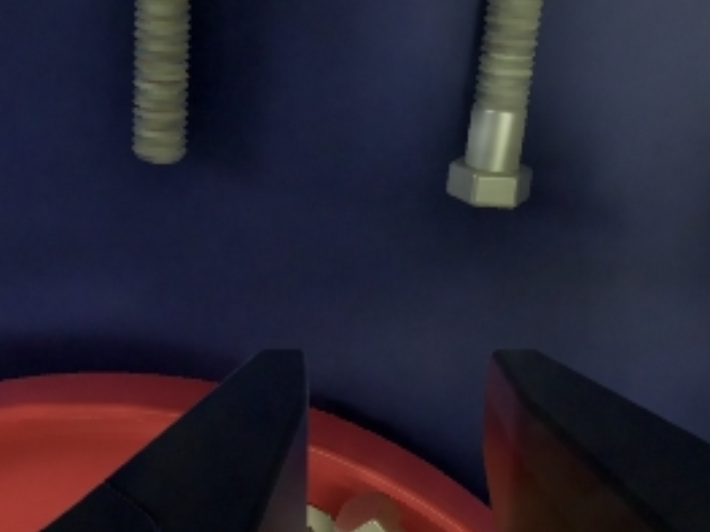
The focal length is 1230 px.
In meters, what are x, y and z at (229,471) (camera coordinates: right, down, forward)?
(-0.008, 0.013, 0.078)

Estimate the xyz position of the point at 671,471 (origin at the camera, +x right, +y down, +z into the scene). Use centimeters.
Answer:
(2.0, 1.3, 7.9)

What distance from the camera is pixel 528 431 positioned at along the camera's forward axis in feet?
0.305

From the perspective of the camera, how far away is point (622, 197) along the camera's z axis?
0.445ft

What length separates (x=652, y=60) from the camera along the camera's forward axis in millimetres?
130

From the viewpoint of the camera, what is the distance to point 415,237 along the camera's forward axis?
5.36 inches

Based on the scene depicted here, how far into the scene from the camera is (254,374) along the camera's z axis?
99 mm

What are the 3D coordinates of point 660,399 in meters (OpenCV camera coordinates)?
(0.035, 0.015, 0.145)

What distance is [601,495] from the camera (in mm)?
79

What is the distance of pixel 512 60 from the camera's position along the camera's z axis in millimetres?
123

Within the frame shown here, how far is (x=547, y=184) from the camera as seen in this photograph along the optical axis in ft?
0.441

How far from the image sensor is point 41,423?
0.451 ft
